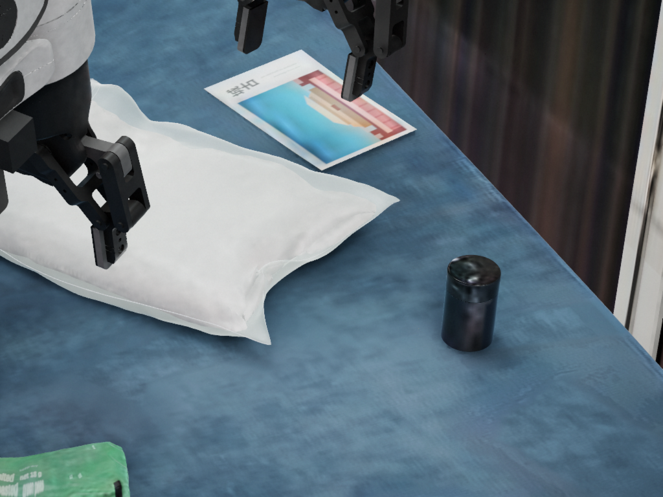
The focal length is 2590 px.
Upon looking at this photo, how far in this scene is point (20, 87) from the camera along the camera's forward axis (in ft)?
4.998

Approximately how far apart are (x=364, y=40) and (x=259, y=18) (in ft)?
0.325

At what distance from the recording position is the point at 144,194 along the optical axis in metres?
1.623

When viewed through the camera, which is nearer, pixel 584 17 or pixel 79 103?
pixel 79 103

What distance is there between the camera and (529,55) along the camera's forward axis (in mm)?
2118

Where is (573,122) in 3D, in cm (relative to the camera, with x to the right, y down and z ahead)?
(19.6, -10.2, 209.1)

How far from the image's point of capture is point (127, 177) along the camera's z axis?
5.272 feet

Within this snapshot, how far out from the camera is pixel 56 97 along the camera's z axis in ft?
5.135

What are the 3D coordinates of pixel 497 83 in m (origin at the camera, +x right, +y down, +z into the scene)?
(0.139, -0.138, 2.168)

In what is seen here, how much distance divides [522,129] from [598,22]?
6.37 inches

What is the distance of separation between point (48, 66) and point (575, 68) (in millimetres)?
648

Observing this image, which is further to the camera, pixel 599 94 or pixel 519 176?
pixel 519 176

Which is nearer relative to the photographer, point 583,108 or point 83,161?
point 83,161

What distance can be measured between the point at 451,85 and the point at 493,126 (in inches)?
2.43

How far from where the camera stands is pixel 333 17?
5.952ft

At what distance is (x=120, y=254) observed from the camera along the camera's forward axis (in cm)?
165.8

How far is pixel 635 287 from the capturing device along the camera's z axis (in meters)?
2.068
